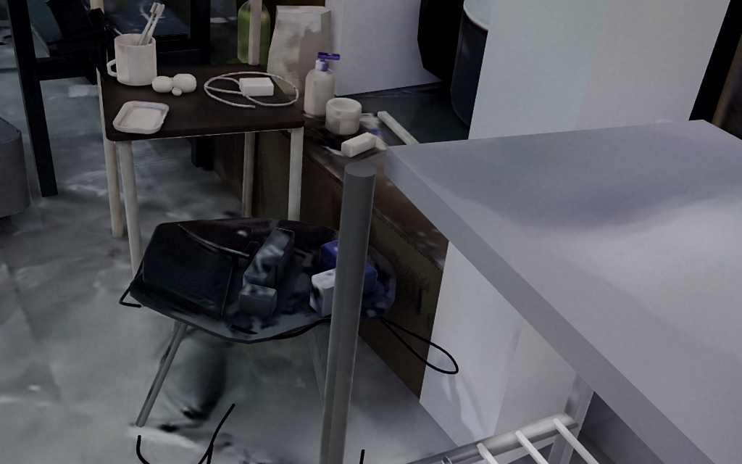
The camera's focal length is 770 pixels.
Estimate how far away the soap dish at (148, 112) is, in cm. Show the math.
True span ≈ 9.1 cm
Edge pixels: (116, 115), (164, 119)
Span in the image = √((164 - 116)² + (119 - 115)²) = 48 px
Depth = focal length × true span / span in the image = 770 × 9.1 / 48 = 146.0 cm
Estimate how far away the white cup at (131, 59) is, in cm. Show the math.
True span ≈ 12.1 cm
Edge pixels: (131, 33), (131, 86)
Span in the image = 86 - 33 = 53 px
Depth = focal length × true span / span in the image = 770 × 12.1 / 53 = 175.8 cm
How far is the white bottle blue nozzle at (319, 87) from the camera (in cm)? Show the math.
True span ≈ 11.3 cm
Edge pixels: (318, 117), (321, 71)
Span in the image = √((321 - 318)² + (117 - 71)²) = 46 px
Depth = focal length × true span / span in the image = 770 × 11.3 / 46 = 189.2 cm
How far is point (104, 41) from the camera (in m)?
1.441
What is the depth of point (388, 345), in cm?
160.6
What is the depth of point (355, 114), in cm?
180.2
